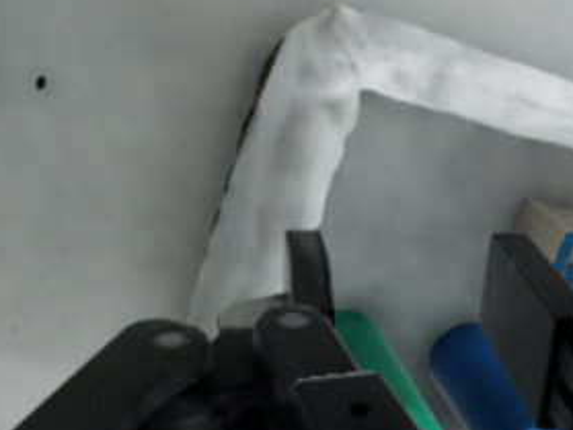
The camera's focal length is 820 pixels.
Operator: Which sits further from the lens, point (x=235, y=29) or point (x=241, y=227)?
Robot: point (x=235, y=29)
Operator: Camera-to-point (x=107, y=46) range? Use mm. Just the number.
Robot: 247
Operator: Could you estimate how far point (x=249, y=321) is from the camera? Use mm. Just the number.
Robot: 135
